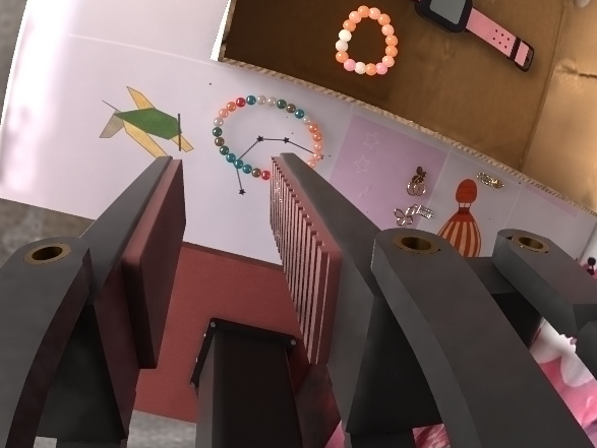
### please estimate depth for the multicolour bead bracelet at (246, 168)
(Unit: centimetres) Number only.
31.9

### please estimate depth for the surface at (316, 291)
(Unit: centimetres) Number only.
6.4

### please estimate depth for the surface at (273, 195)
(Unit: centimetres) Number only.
12.1

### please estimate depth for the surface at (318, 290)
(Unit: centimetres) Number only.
6.3

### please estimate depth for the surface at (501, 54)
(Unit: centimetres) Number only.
32.4

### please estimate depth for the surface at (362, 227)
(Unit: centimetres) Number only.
6.9

